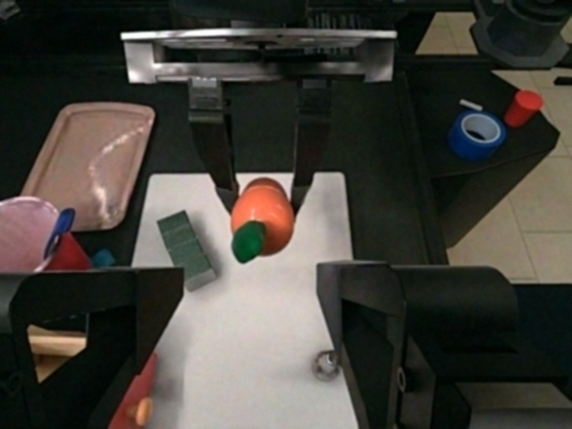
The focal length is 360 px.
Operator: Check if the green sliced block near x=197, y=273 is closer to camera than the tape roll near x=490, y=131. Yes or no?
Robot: yes
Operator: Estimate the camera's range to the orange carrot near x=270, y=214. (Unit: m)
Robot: Around 0.203 m.
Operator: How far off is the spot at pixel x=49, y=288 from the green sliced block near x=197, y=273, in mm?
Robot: It's about 337 mm.
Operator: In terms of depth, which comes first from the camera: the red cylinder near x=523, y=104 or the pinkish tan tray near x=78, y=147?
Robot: The pinkish tan tray, by the look of it.
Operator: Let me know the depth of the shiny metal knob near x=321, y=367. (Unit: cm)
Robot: Roughly 36.7 cm from the viewpoint.
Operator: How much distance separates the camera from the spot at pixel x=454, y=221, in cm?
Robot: 101.7 cm.
